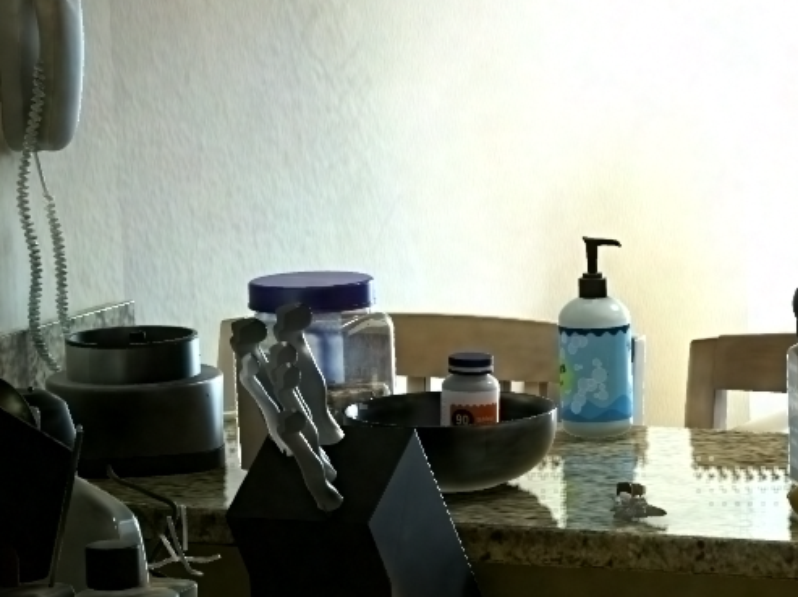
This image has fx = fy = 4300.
| the knife block located at (386, 567) depth estimate | 345 cm. |
| the wall telephone located at (21, 46) depth estimate | 405 cm. |
| the blue pump bottle located at (594, 384) depth estimate | 400 cm. |
| the blue pump bottle located at (594, 384) physical width | 7 cm. |
